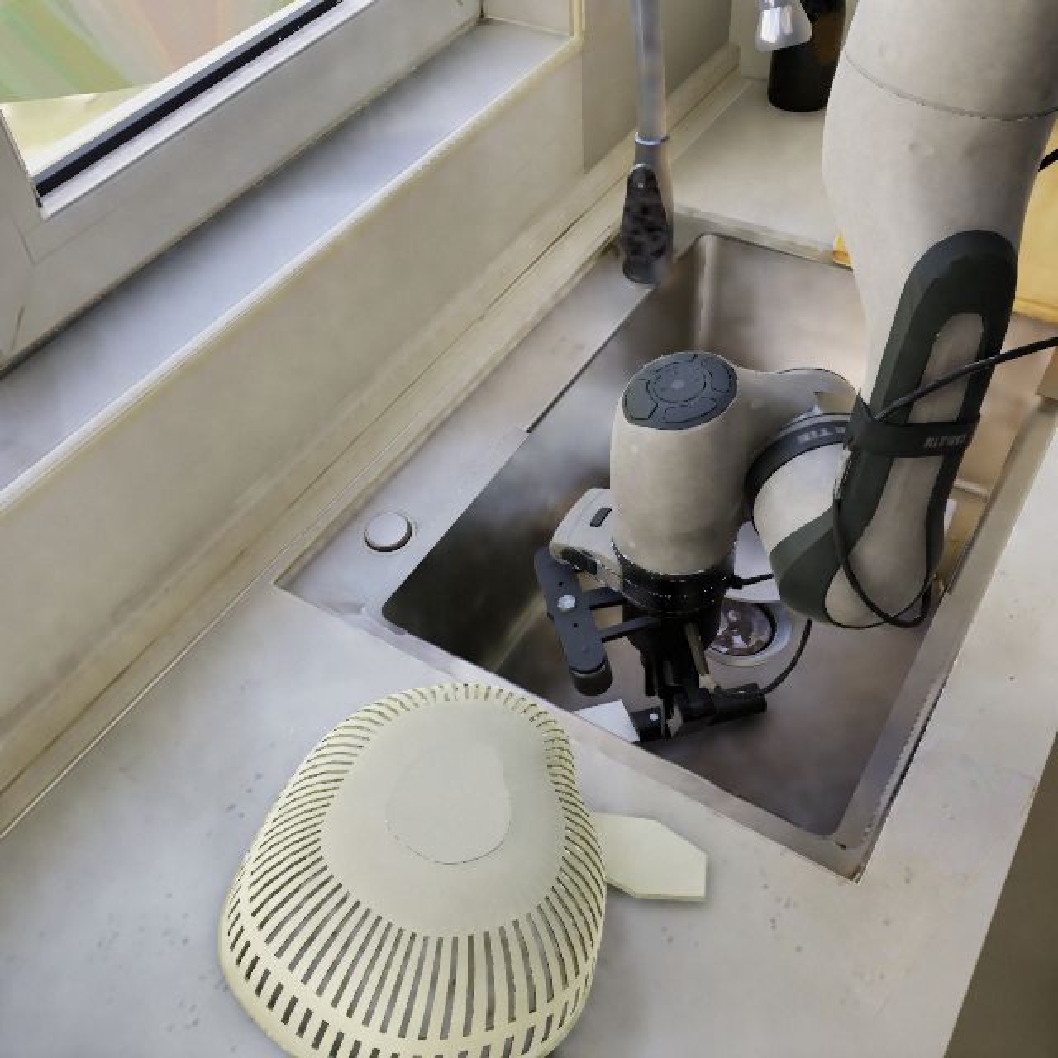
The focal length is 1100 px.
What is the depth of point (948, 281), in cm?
53.1
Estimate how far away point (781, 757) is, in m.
0.94
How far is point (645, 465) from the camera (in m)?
0.67
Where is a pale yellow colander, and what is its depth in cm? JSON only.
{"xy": [478, 830], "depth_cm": 55.0}
